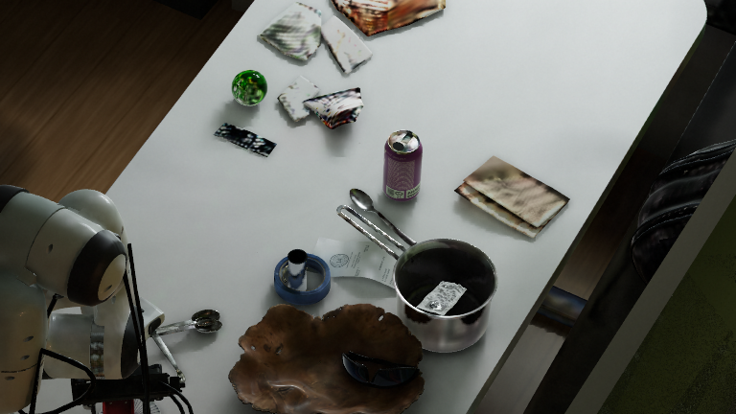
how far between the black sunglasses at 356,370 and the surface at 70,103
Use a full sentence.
The surface at 70,103 lies at a distance from the black sunglasses at 356,370 of about 1.68 metres.
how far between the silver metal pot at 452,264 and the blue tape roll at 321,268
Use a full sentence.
The blue tape roll at 321,268 lies at a distance from the silver metal pot at 452,264 of about 0.22 metres.
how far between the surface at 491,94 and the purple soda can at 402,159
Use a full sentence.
The purple soda can at 402,159 lies at a distance from the surface at 491,94 of about 0.34 metres.
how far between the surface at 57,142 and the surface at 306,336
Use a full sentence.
The surface at 306,336 lies at a distance from the surface at 57,142 of about 1.51 metres.
